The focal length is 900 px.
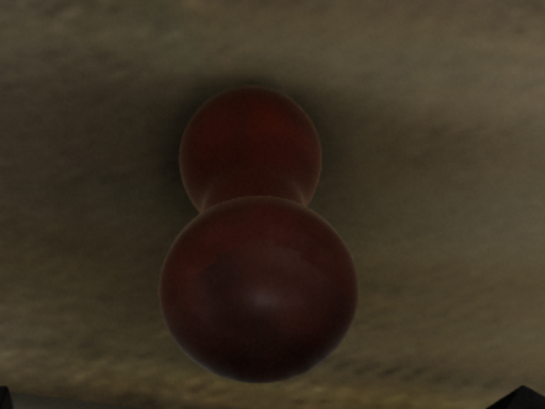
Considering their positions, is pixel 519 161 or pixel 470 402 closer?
pixel 519 161

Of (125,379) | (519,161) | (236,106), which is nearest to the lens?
(236,106)

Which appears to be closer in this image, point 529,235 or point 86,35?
point 86,35

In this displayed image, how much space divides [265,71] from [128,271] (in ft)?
0.166

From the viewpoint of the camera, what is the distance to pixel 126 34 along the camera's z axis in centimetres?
15.5

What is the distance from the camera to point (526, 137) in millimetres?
169

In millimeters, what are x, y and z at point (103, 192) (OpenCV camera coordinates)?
(-32, -2, 170)

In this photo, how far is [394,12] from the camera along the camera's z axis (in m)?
0.155

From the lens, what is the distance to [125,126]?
0.163 m

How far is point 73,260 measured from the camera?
17.8 centimetres

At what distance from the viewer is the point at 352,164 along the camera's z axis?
0.557 ft

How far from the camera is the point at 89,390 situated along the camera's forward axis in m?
0.195

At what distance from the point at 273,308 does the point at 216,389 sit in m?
0.087

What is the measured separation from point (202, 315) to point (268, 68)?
58 mm

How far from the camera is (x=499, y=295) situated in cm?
18.7

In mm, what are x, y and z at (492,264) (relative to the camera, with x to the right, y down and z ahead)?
(44, 12, 183)

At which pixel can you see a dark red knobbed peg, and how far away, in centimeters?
(258, 147), 14.4 centimeters
